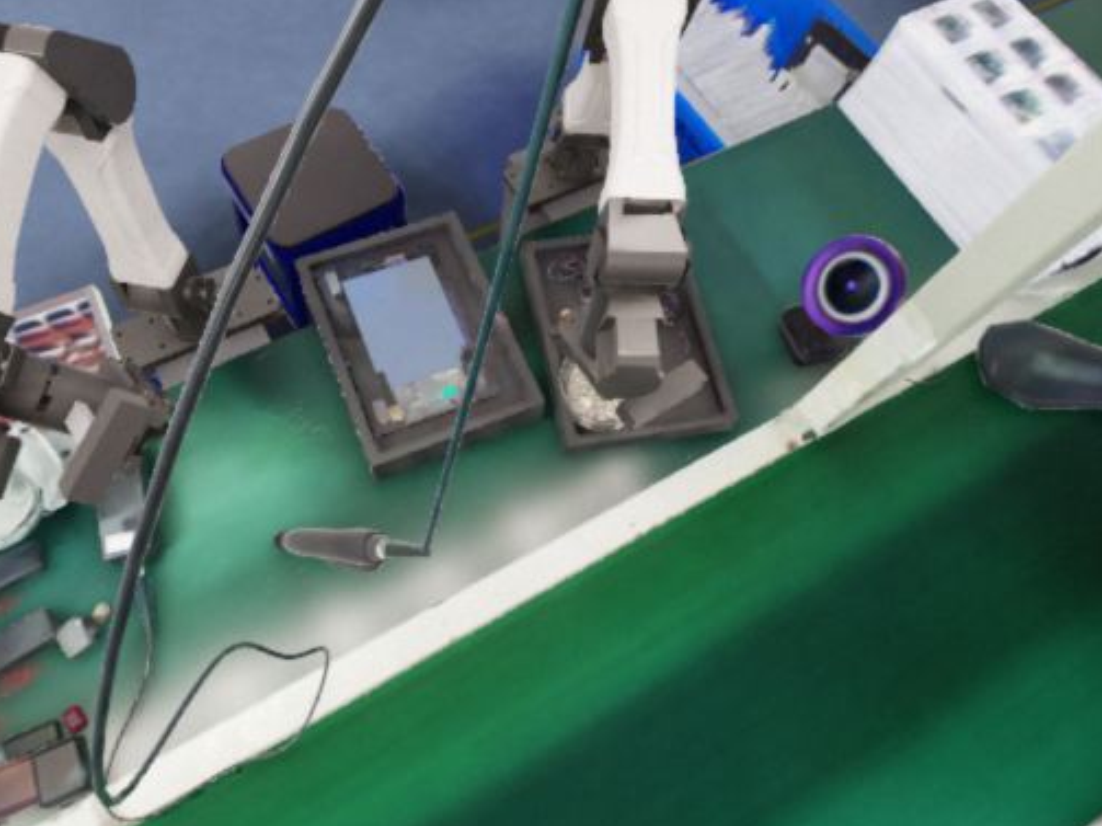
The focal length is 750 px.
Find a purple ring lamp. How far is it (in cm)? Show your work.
Pixel: (831, 285)
Endpoints: (785, 346), (893, 249)
Apparent size = sqrt((893 - 785)**2 + (346 - 249)**2) = 145 px
Actual size ~ 18.7 cm
Depth = focal length * actual size / apparent size = 750 * 18.7 / 145 = 96.7 cm
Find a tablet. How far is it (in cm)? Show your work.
Pixel: (410, 369)
Endpoints: (344, 356), (464, 311)
Apparent size = sqrt((464 - 344)**2 + (356 - 311)**2) = 128 px
Actual size ~ 15.8 cm
Depth = focal length * actual size / apparent size = 750 * 15.8 / 128 = 92.6 cm
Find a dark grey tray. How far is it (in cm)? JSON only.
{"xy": [476, 299], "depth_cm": 95.8}
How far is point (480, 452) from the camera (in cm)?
92.3
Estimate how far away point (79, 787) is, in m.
0.74
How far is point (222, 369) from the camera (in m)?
0.94
